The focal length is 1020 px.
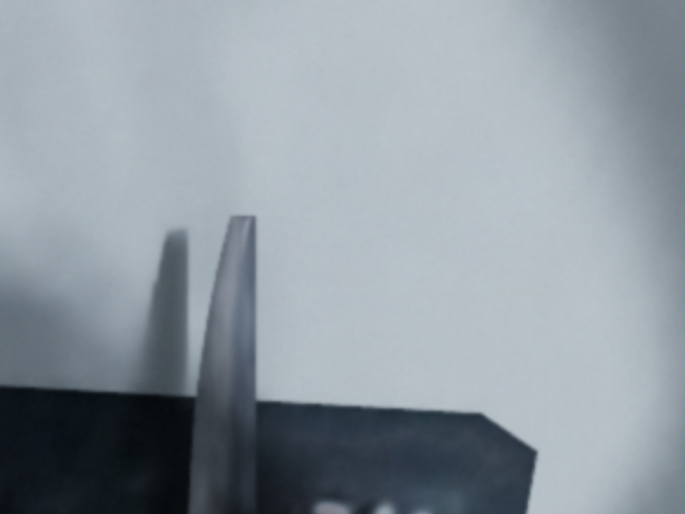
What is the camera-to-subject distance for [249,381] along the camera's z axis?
147mm

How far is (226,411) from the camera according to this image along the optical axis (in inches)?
5.80

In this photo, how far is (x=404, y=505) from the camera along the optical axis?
0.650 ft

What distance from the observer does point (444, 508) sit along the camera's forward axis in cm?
19.9

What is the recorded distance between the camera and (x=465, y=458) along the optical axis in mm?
197

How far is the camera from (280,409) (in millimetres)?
191

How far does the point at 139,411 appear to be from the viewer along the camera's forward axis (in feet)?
0.620

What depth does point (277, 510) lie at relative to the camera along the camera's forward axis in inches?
7.73

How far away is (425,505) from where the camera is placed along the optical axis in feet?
0.651
